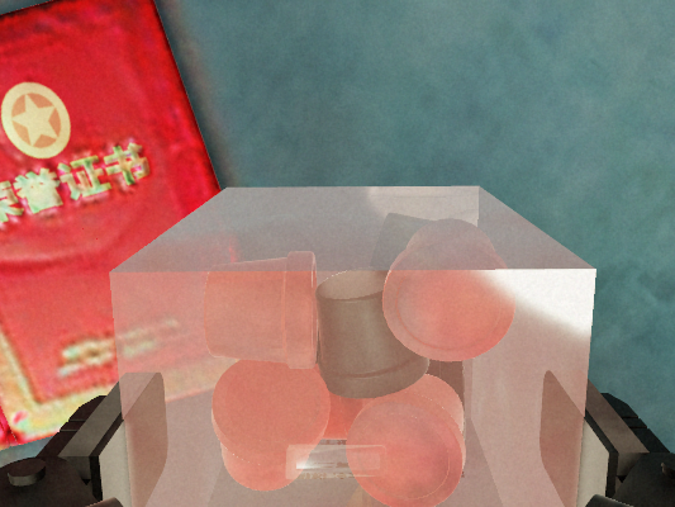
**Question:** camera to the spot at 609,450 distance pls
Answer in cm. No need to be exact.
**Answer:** 11 centimetres

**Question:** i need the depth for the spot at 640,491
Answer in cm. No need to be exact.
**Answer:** 9 centimetres

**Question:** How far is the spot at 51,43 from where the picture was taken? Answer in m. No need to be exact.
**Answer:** 0.34 metres

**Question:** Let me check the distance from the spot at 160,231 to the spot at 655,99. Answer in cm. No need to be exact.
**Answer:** 27 centimetres

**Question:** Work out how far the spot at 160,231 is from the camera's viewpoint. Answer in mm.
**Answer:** 360 millimetres

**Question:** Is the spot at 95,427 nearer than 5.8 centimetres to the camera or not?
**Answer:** no

